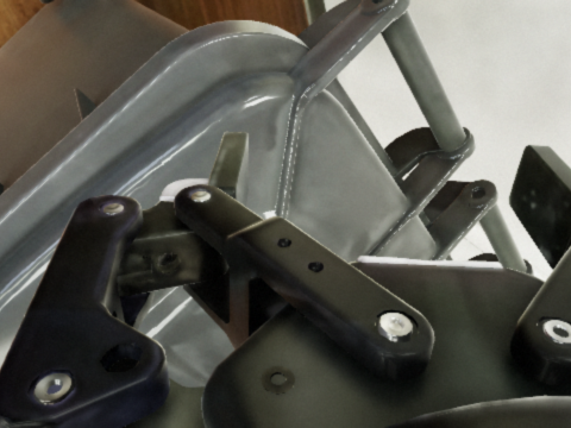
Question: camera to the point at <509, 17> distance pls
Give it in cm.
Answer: approximately 74.6 centimetres

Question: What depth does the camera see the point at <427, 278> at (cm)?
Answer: approximately 9.8 centimetres

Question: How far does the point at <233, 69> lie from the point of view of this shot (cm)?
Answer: approximately 33.1 centimetres

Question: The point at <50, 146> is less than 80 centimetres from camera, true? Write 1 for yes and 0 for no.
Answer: 1

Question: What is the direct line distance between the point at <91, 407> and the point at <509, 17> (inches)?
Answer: approximately 32.7 inches

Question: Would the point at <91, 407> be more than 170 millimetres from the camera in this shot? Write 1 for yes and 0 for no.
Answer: 0

